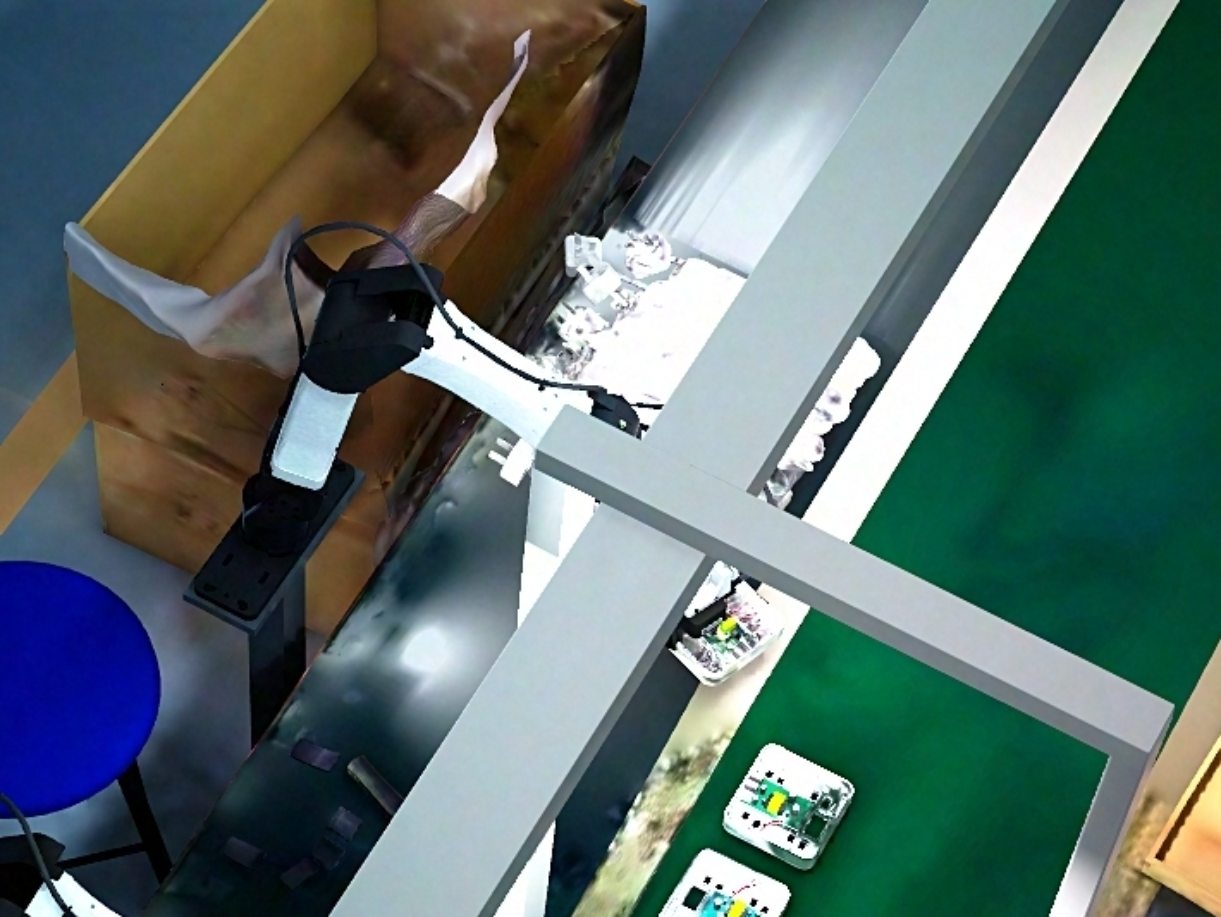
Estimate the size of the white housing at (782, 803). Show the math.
Actual span ~ 9.9 cm
Opposite edges: (742, 782), (833, 830)
Span in pixels = sqrt((833 - 742)**2 + (830 - 782)**2) = 103 px
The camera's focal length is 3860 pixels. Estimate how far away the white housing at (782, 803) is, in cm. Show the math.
Depth = focal length * actual span / span in pixels = 3860 * 9.9 / 103 = 371.0 cm
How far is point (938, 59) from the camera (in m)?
2.770
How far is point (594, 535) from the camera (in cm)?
253.7
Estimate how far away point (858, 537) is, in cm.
386.4
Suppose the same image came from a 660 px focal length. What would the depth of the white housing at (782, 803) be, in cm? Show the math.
Depth = focal length * actual span / span in pixels = 660 * 9.9 / 103 = 63.4 cm
